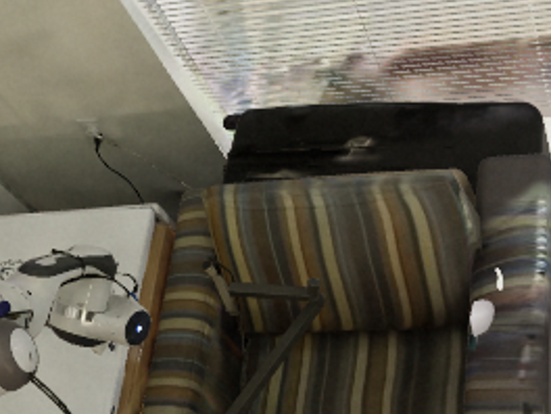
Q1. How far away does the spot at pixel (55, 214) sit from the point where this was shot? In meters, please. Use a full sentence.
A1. From the lens, the spot at pixel (55, 214) is about 2.67 meters away.

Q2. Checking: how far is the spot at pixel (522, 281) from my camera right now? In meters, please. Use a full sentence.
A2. Along the camera's viewing axis, the spot at pixel (522, 281) is 2.21 meters out.

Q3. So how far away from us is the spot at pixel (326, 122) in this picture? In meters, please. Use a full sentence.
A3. The spot at pixel (326, 122) is at a depth of 2.77 meters.

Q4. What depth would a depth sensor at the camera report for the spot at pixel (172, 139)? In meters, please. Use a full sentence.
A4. The camera sees the spot at pixel (172, 139) at a depth of 3.02 meters.

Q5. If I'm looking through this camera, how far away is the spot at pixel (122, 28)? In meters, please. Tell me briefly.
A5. The depth at the spot at pixel (122, 28) is 2.61 meters.

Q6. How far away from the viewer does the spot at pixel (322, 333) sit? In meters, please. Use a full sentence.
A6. The distance between the camera and the spot at pixel (322, 333) comes out to 2.51 meters.

